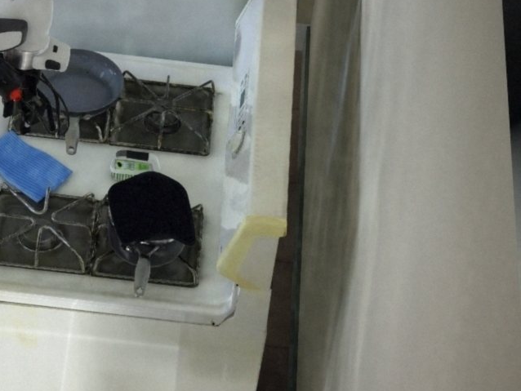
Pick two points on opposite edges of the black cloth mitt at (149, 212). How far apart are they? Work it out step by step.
Physical size ~ 16.7 cm
Endpoints: (112, 219), (190, 205)
Size in the image = sqrt((190 - 112)**2 + (219 - 205)**2) = 79 px
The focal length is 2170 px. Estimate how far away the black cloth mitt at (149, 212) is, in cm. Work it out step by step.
Depth = focal length * physical size / size in the image = 2170 * 16.7 / 79 = 458.7 cm
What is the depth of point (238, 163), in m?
4.358
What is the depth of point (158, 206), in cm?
432.0
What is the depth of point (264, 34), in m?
4.556
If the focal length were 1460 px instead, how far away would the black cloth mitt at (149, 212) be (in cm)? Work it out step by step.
Depth = focal length * physical size / size in the image = 1460 * 16.7 / 79 = 308.6 cm
